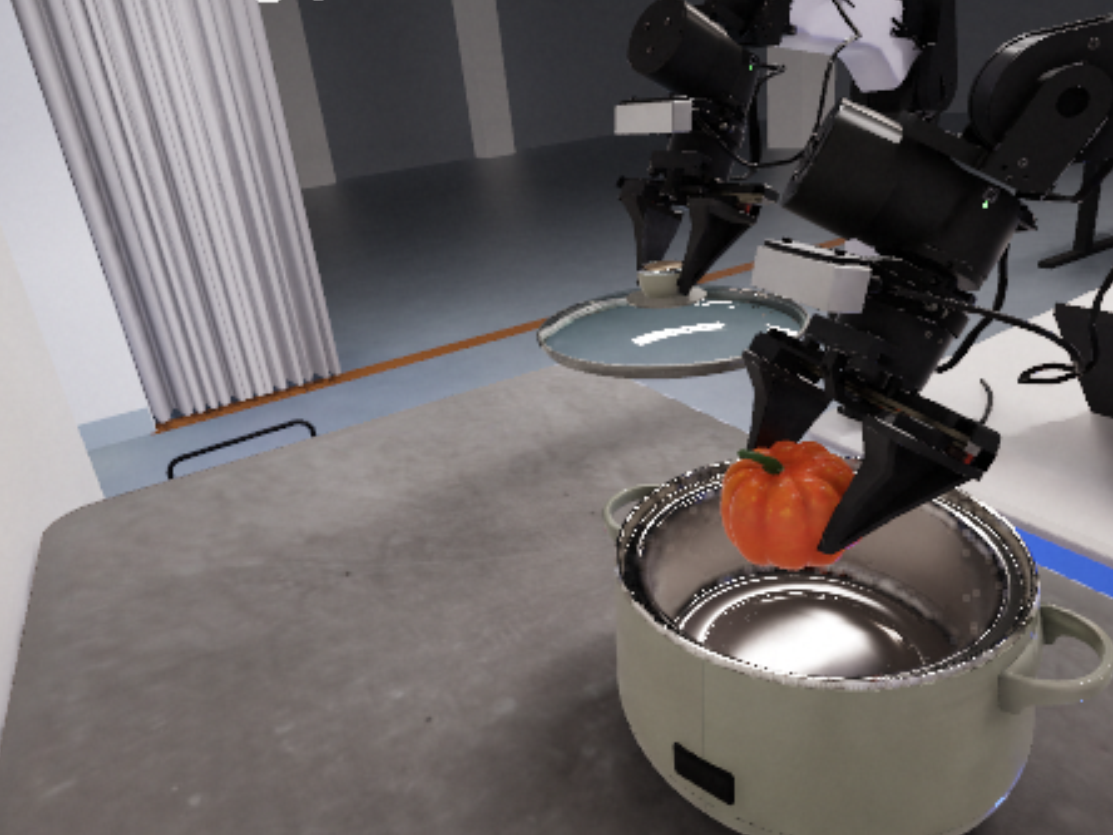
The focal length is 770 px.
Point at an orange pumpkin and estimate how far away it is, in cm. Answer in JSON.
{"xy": [768, 500], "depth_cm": 41.0}
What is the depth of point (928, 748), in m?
0.371
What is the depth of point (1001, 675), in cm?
37.3
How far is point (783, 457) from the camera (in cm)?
44.0
